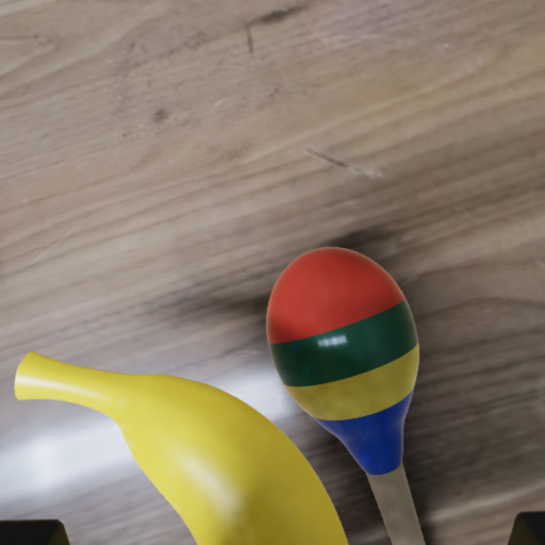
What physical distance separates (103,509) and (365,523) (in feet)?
0.377

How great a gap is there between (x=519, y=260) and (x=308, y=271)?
0.368 ft

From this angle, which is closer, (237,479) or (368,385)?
(237,479)

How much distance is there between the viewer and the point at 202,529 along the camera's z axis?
12.2 centimetres

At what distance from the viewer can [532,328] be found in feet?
0.753

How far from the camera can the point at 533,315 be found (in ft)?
0.755

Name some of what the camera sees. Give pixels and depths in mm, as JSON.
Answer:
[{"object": "yellow toy banana", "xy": [266, 474], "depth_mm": 122}, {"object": "colourful maraca", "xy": [340, 335], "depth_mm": 171}]

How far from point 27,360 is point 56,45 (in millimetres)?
168

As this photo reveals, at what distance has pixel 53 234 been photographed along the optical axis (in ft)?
0.759

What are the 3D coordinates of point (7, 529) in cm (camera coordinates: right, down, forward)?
(-2.4, 2.4, 4.7)

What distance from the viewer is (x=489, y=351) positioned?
228 millimetres

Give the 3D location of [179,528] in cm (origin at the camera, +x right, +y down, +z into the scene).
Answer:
(-4.1, 11.2, 22.1)

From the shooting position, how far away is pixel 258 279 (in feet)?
0.756

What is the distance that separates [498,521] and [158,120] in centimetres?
23.7

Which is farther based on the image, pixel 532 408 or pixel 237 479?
pixel 532 408

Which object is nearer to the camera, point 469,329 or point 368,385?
point 368,385

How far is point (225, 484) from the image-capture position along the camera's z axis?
0.393 feet

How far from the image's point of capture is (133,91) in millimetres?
237
